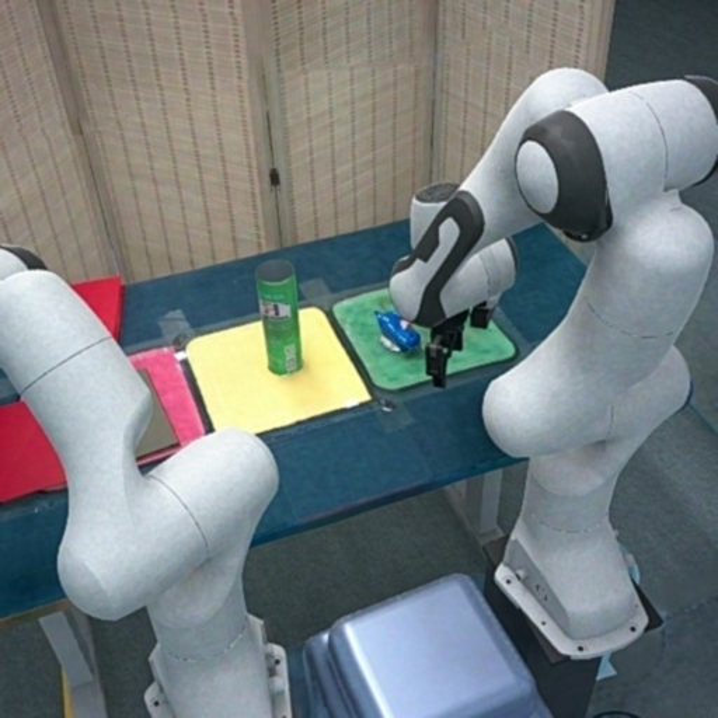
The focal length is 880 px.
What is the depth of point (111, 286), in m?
1.77
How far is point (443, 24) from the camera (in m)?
2.01
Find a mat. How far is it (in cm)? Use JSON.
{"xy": [181, 400], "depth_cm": 155.1}
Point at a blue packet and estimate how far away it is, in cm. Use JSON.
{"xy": [404, 341], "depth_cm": 158.6}
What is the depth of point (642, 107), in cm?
78.3
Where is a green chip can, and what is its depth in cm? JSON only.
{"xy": [282, 324], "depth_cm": 150.9}
